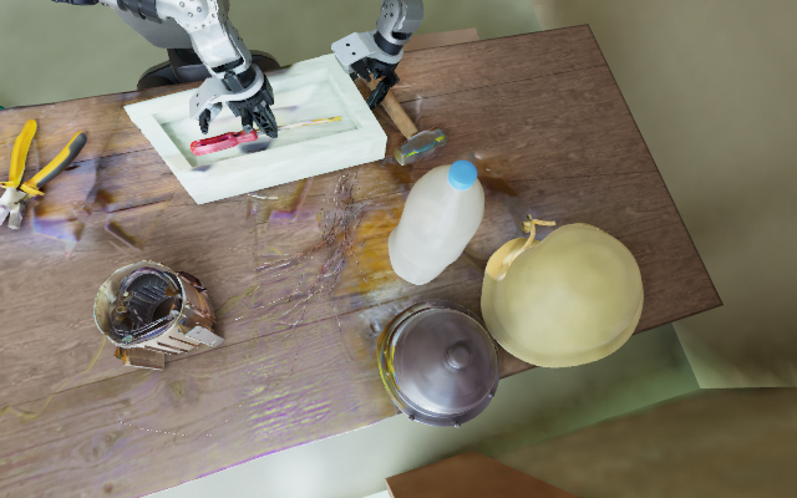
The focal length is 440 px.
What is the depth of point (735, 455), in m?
0.86
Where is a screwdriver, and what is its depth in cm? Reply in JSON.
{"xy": [197, 148], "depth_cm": 69.9}
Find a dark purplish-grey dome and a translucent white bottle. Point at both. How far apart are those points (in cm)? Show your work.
Dark purplish-grey dome: at (463, 371), depth ≈ 58.3 cm
Translucent white bottle: at (420, 252), depth ≈ 60.4 cm
Difference across the image ≈ 16.9 cm
Depth difference = 60.4 - 58.3 = 2.1 cm
Distance = √(difference across the image² + depth difference²) = √(16.9² + 2.1²) = 17.0 cm
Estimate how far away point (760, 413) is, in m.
1.09
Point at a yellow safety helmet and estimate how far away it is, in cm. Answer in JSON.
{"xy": [590, 277], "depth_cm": 64.7}
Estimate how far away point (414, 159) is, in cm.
83.8
